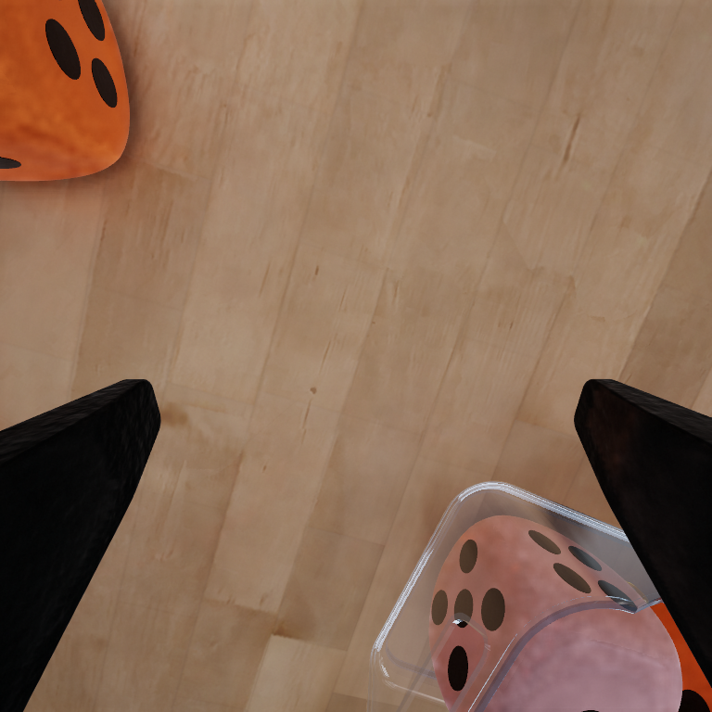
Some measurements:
planar end effector move to the clear plastic box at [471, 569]: 1.8 in to the right, 4.4 in down.
wrist cam up-down from the tool axis to the point at [400, 421]: 3.6 in down.
Image up/down needed from the tool axis for the point at [125, 54]: Up.
Euclidean distance to the point at [266, 386] from fingertips: 5.8 in.
side offset from the fingertips to the point at [400, 421]: 0.9 in to the right.
left/right shift for the point at [125, 54]: 4.2 in to the left.
